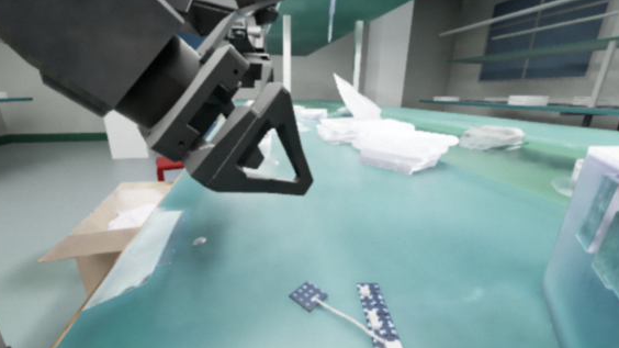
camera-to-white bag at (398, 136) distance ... 15.2 in.
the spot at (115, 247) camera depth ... 31.6 in.
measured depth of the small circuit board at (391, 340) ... 4.8 in.
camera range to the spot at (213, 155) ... 4.7 in.
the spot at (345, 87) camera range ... 24.1 in.
